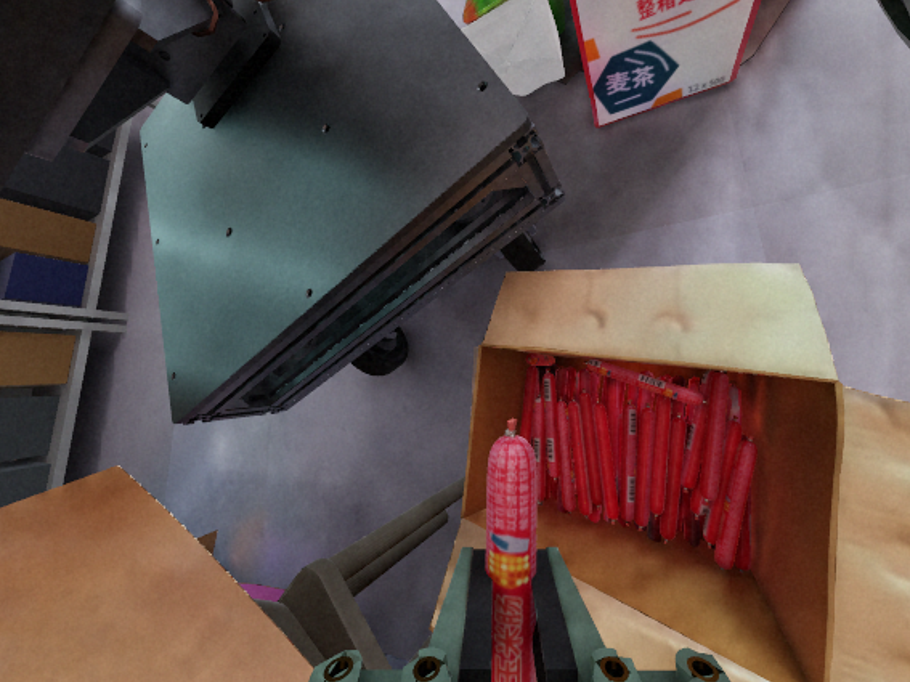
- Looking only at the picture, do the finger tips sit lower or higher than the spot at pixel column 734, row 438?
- Lower.
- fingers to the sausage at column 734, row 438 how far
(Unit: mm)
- Roughly 347 millimeters.
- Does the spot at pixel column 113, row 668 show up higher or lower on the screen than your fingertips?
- Lower.
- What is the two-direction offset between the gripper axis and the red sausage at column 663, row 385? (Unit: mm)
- Right by 199 millimeters, up by 51 millimeters.
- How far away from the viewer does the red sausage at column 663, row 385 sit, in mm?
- Roughly 394 millimeters.
